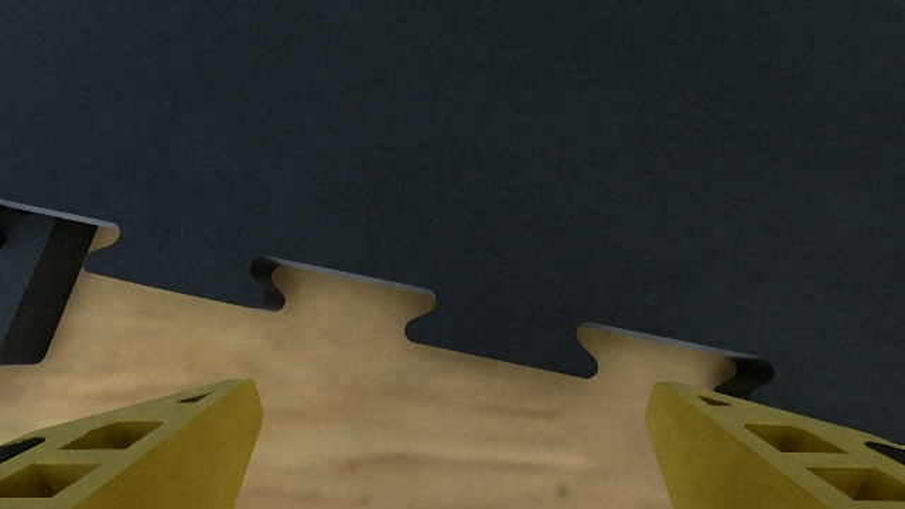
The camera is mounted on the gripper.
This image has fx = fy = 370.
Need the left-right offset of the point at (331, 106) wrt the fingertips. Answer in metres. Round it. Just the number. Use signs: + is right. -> -0.05
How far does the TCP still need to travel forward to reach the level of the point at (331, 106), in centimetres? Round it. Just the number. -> 9
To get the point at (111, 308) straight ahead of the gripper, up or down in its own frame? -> down
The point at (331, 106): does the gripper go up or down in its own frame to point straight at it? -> up
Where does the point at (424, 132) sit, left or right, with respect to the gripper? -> left
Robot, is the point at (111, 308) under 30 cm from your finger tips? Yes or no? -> Yes.
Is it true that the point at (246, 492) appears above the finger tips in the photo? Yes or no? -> No.
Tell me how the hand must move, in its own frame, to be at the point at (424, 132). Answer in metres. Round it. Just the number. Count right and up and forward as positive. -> -0.01, 0.05, 0.09
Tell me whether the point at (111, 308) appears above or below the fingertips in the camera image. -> Above.
